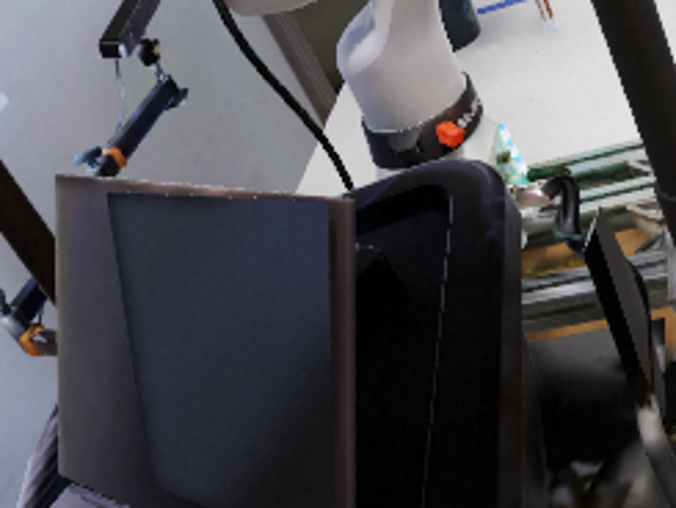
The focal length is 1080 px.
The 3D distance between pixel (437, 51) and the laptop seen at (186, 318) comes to 44.4cm.
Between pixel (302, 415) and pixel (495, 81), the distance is 94.8cm.
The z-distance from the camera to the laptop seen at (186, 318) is 68.3cm.
